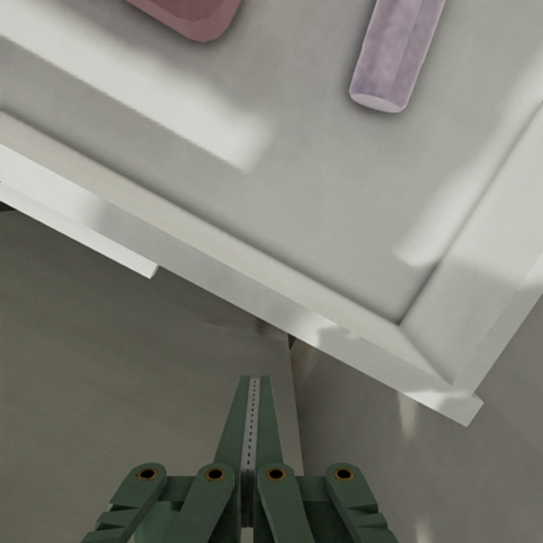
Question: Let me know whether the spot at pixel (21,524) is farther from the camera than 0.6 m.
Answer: No

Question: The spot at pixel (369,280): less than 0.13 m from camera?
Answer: No

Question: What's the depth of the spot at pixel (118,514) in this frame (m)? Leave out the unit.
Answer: 0.114

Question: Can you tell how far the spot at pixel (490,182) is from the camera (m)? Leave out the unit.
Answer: 0.302

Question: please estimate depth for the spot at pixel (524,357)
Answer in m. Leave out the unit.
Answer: 0.294

